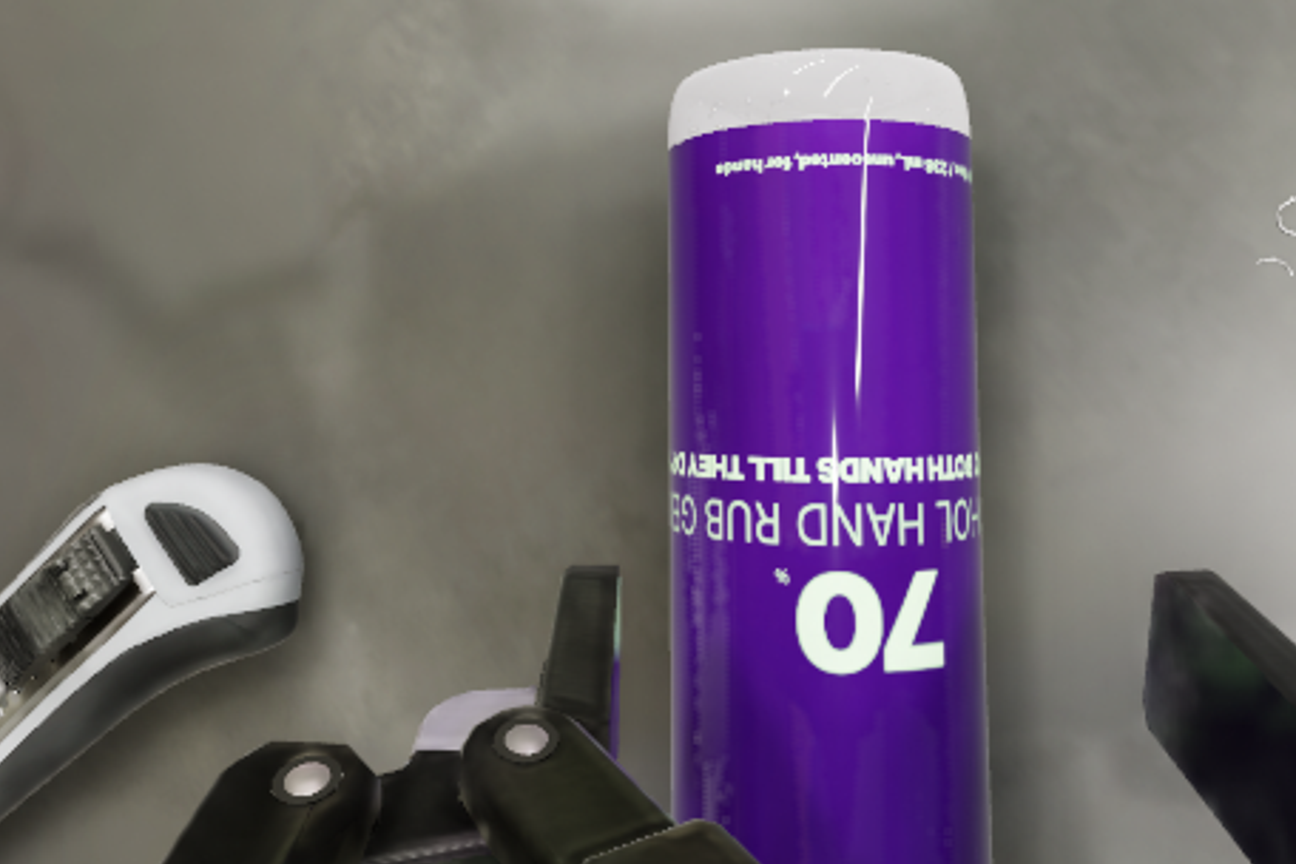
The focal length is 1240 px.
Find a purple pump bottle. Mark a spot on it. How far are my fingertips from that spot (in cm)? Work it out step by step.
Where the fingertips would meet: pixel (868, 611), depth ≈ 16.3 cm
Purple pump bottle: pixel (800, 410), depth ≈ 17.3 cm
Ahead = object depth − fingertip depth = 17.3 − 16.3 = 1.0 cm
Right of the fingertips ≈ -0.7 cm
Down from the fingertips ≈ -2.5 cm
Total distance = √(ahead² + right² + down²) = √(1.0² + (-0.7)² + (-2.5)²) = 2.8 cm
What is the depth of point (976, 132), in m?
0.217
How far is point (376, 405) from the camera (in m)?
0.247
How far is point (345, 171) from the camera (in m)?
0.254
